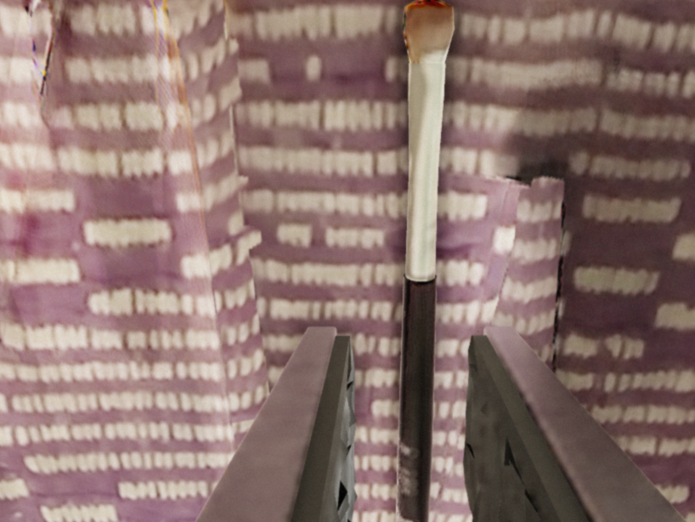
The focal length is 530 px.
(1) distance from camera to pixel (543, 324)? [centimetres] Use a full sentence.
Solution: Relative to the camera, pixel (543, 324) sits at a depth of 8.3 cm.
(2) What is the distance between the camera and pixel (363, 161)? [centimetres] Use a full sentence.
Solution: In this image, the depth of pixel (363, 161) is roughly 7.6 cm.
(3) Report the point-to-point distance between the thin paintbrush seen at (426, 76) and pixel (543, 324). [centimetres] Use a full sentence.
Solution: The direct distance between the thin paintbrush seen at (426, 76) and pixel (543, 324) works out to 4.3 cm.
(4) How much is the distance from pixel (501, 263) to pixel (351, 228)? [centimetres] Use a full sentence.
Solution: The straight-line distance between pixel (501, 263) and pixel (351, 228) is 2.4 cm.
